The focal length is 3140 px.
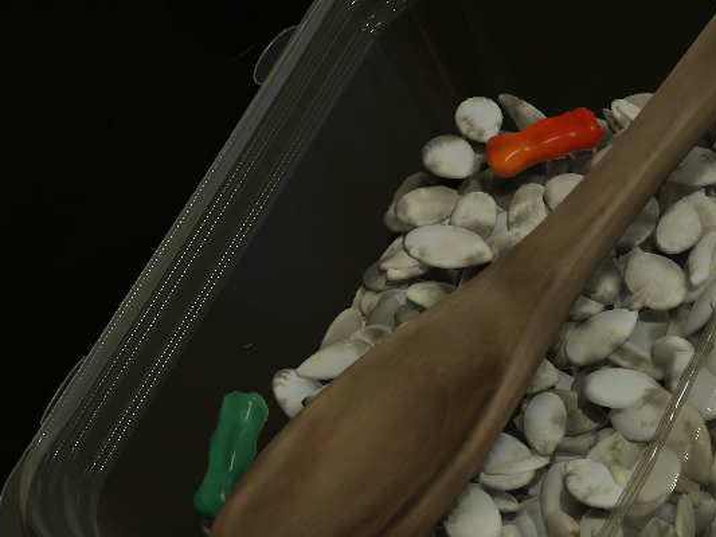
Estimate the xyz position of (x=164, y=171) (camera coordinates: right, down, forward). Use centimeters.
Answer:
(-4.7, -2.4, 76.5)

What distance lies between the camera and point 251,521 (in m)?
0.618

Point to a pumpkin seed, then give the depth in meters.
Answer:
(676, 219), 0.640 meters

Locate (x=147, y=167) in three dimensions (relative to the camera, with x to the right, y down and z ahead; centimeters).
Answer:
(-5.2, -2.5, 76.9)

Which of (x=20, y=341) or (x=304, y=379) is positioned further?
(x=20, y=341)

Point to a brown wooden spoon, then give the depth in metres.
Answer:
(434, 404), 0.608 metres

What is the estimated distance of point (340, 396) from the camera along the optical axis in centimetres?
62.3

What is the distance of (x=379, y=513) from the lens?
602mm

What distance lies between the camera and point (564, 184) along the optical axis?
26.00 inches

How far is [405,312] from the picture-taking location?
65.9cm

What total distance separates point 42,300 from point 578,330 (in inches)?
6.59

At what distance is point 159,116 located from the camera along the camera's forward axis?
2.564ft

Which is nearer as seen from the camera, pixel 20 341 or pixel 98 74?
pixel 20 341

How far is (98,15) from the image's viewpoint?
82.2 cm

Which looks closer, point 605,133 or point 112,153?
point 605,133

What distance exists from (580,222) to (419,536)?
0.069m

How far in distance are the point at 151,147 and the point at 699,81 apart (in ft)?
0.659

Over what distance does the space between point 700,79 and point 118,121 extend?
0.708 feet

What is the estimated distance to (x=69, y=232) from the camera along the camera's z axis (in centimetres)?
76.1
